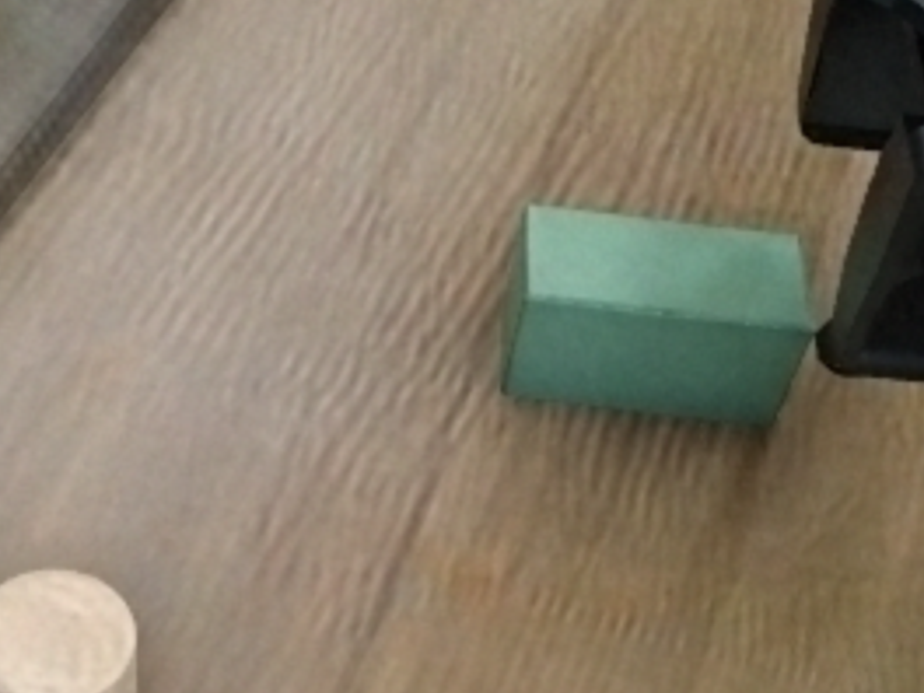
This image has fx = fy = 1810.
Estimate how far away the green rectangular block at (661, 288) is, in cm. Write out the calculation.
True span ≈ 4.1 cm
Endpoints: (647, 412), (670, 220)
Span in the image = √((670 − 647)² + (412 − 220)²) = 193 px
Depth = focal length × true span ÷ span in the image = 1810 × 4.1 ÷ 193 = 38.5 cm
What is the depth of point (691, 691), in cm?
35.3
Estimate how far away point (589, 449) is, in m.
0.390
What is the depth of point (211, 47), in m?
0.466
